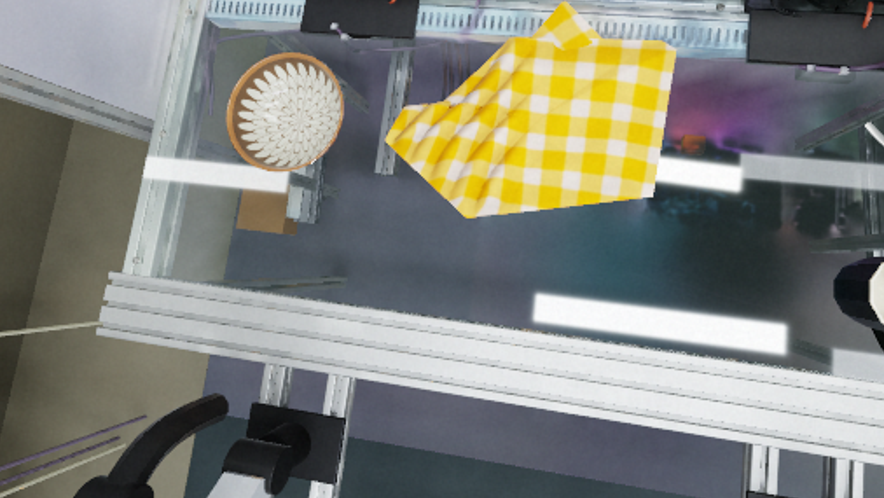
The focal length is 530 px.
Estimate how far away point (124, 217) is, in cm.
159.7
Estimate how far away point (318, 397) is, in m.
1.436
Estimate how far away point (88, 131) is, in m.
1.661
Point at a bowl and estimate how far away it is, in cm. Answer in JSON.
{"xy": [271, 133], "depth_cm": 72.9}
